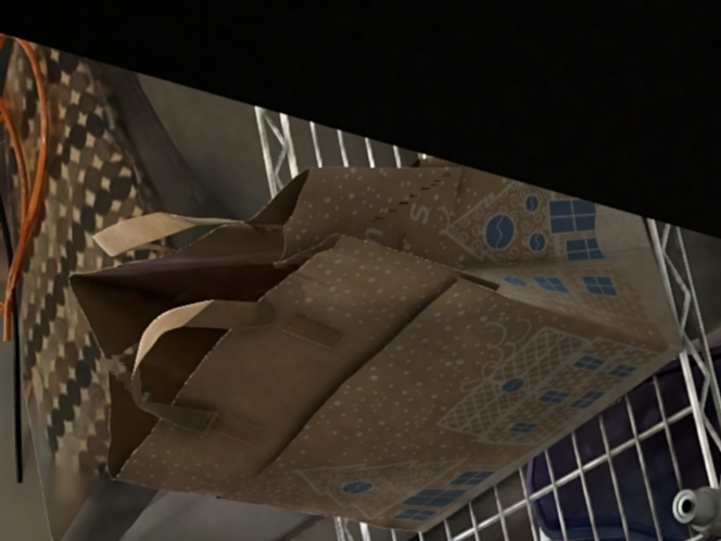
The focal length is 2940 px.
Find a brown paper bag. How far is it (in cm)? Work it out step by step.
Pixel: (368, 315)
Opposite edges: (110, 403), (664, 287)
Apparent size = sqrt((664 - 110)**2 + (403 - 287)**2) = 566 px
Actual size ~ 42.0 cm
Distance from the camera = focal length * actual size / apparent size = 2940 * 42.0 / 566 = 218.2 cm
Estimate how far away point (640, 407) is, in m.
2.445
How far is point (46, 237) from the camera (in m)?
3.447
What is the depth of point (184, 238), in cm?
323.2
